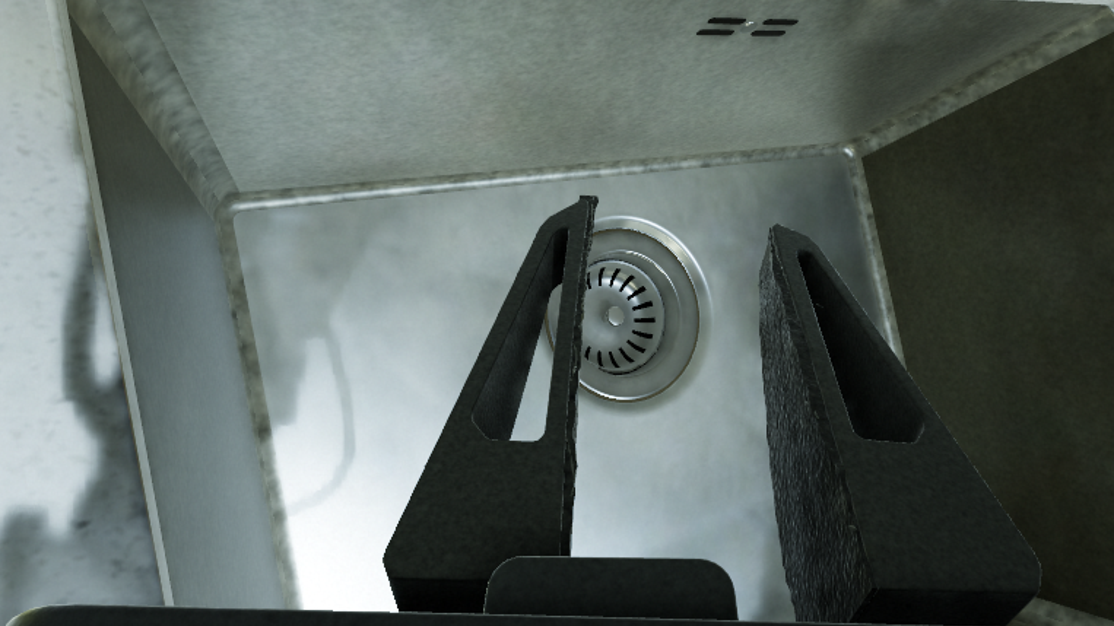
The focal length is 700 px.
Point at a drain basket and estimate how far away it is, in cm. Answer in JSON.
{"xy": [608, 334], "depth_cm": 49.3}
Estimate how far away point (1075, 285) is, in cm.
44.5
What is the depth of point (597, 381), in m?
0.450
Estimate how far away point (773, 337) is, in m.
0.105
